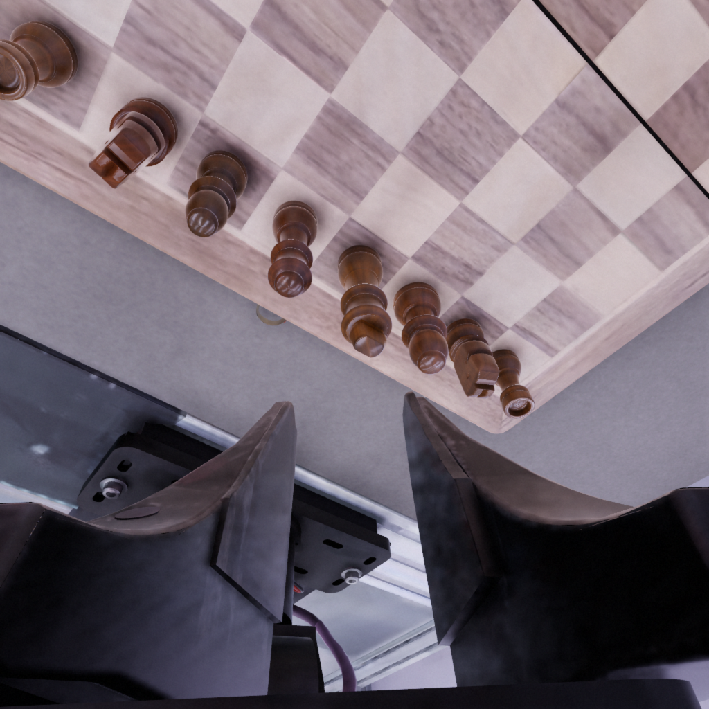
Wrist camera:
Q: Does the dark chess rook at (25, 50) appear closer to the camera than the dark chess king at (361, 262) in this picture? Reply YES or NO.
A: YES
Q: Order the dark chess bishop at (212, 174) and the dark chess knight at (480, 378) by distance to the camera: which is closest?
A: Of the dark chess bishop at (212, 174) and the dark chess knight at (480, 378), the camera is closer to the dark chess bishop.
Q: Need to know if the point at (144, 157) is further from the camera than the point at (563, 299). Reply YES or NO.
A: NO
Q: Report the depth value at the point at (617, 539). I need it in millimetres.
A: In camera coordinates, the point at (617, 539) has a depth of 40 mm.
Q: How much distance separates the camera from the point at (185, 100)? I need it in millimetres.
A: The depth of the point at (185, 100) is 165 mm.
Q: Report the depth value at the point at (690, 284). I need it in millimetres.
A: The camera sees the point at (690, 284) at a depth of 220 mm.
Q: How far into the scene is the point at (210, 397), counting from the camera? I need it in millimetres.
A: From the lens, the point at (210, 397) is about 286 mm away.
Q: Camera-to-point at (372, 464) range? I need it in millimetres.
A: The point at (372, 464) is at a depth of 331 mm.
